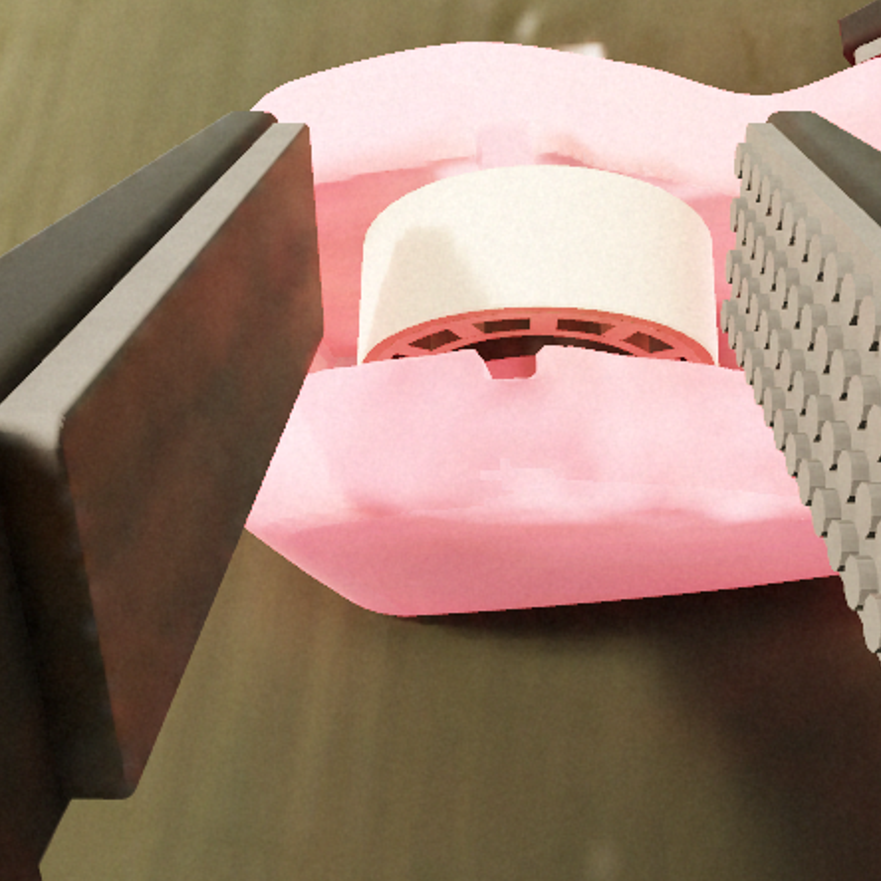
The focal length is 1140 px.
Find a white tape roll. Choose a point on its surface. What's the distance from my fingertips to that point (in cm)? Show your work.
Where the fingertips would meet: pixel (521, 230), depth ≈ 10.6 cm
White tape roll: pixel (512, 260), depth ≈ 11.1 cm
Forward = object depth - fingertip depth = 11.1 - 10.6 = 0.5 cm
Right of the fingertips ≈ -0.1 cm
Down from the fingertips ≈ 0.2 cm
Distance = √(forward² + right² + down²) = √(0.5² + (-0.1)² + 0.2²) = 0.5 cm
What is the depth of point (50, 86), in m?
0.194
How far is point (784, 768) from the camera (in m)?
0.135
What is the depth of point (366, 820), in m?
0.143
